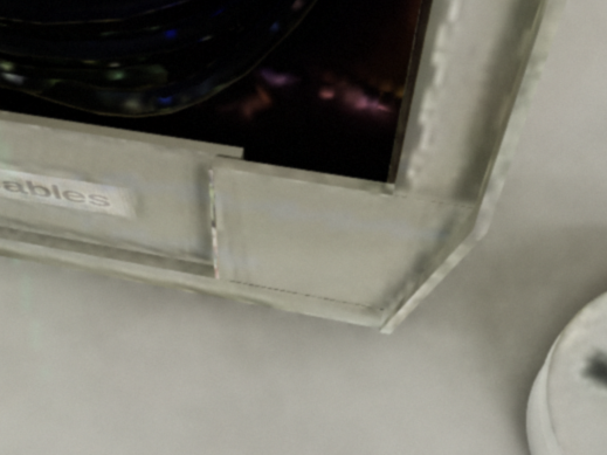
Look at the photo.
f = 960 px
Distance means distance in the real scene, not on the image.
Distance from the spot at pixel [238, 282] to the spot at pixel [60, 55]? Round it. Answer in a sentence. The spot at pixel [238, 282] lies at a distance from the spot at pixel [60, 55] of about 7 centimetres.
Guess how far the spot at pixel [360, 45] is from the lens. Round it. Answer in a sentence. The depth of the spot at pixel [360, 45] is 22 centimetres.
In this picture, how far from the camera is the spot at pixel [144, 214]? Round it. Answer in a sentence. The camera is separated from the spot at pixel [144, 214] by 21 centimetres.
distance from camera to the spot at pixel [60, 55]? Round it. Answer in a sentence. The depth at the spot at pixel [60, 55] is 20 centimetres.
Tell me how far into the scene the spot at pixel [289, 71] sits, measured from the camera. Round it. Answer in a sentence. The z-distance from the camera to the spot at pixel [289, 71] is 22 centimetres.
What is the depth value of the spot at pixel [262, 14]? Round it. Answer in a sentence. In camera coordinates, the spot at pixel [262, 14] has a depth of 22 centimetres.
